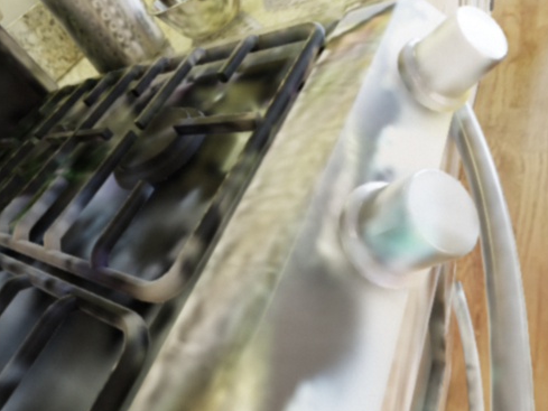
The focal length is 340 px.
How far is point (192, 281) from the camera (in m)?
0.164
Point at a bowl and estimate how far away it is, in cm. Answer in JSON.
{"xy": [213, 17], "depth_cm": 39.0}
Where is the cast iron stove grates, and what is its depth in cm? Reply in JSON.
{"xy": [68, 304], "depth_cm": 17.8}
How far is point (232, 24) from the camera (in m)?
0.411
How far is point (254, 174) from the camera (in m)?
0.192
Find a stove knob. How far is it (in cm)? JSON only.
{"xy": [462, 55], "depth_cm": 16.9}
